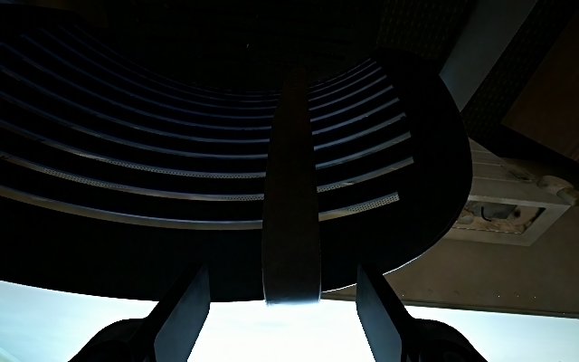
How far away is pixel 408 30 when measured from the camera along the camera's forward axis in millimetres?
768

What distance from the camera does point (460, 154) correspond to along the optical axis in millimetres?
163

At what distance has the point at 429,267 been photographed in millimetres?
451

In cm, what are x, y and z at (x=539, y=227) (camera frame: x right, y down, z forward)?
(52.9, 9.9, 49.9)

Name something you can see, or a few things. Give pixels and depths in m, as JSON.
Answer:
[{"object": "black chair", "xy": [156, 70], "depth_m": 0.349}, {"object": "belt", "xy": [294, 258], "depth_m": 0.148}]

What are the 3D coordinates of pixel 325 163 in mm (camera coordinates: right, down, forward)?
(33, -16, 218)

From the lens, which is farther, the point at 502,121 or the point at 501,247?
the point at 502,121

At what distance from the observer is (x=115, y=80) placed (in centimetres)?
28.2

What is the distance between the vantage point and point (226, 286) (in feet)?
0.566

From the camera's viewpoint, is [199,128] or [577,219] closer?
[199,128]

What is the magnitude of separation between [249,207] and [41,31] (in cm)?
31.0

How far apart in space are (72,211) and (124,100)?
34.5 cm

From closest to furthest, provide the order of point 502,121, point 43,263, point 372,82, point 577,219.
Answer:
point 43,263
point 372,82
point 577,219
point 502,121

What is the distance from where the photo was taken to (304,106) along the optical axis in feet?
0.855

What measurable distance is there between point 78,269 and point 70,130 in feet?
0.432

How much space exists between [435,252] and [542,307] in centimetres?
17.3

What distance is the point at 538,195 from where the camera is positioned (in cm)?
48.0

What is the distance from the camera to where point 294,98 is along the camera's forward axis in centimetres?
28.8
